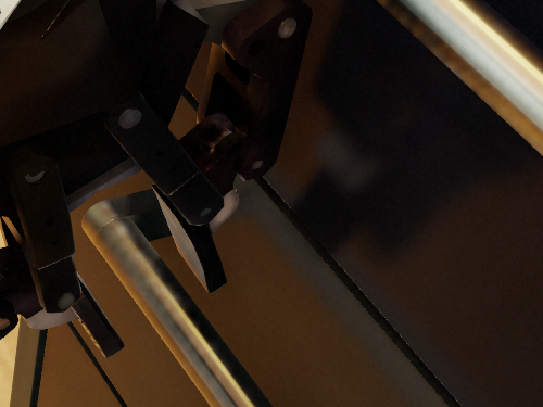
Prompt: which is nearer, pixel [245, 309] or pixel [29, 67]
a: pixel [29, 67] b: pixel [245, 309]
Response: a

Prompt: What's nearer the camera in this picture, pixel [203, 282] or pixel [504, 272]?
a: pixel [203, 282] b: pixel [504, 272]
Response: b

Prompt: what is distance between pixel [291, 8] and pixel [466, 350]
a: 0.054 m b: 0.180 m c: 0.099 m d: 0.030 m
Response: c

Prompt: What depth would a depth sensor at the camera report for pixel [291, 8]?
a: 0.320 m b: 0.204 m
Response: a

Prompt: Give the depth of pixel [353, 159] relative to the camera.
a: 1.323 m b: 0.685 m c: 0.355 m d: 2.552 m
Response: c

